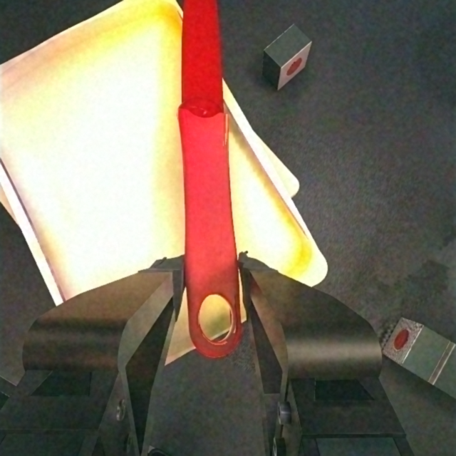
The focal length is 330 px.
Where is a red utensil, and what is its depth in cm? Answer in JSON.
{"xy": [213, 163], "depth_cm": 14.9}
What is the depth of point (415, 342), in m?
0.247
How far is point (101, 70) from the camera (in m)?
0.206
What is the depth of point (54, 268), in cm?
18.9
